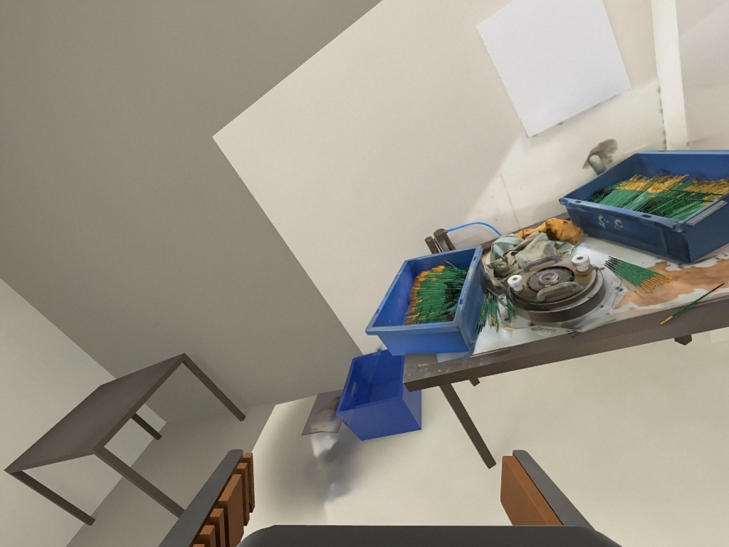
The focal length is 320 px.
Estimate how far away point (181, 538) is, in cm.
6.2
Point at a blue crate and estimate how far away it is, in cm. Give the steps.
Location: (387, 324)
Edges: (380, 303), (481, 298)
Size in pixels = √((481 − 380)² + (303 − 298)²) = 101 px
Real size ≈ 35.0 cm
Distance from the camera = focal length × real size ÷ size in pixels = 320 × 35.0 ÷ 101 = 110.9 cm
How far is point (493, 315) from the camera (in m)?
1.000
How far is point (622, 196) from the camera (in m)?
1.012
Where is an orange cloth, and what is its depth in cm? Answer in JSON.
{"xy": [552, 226], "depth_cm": 109.4}
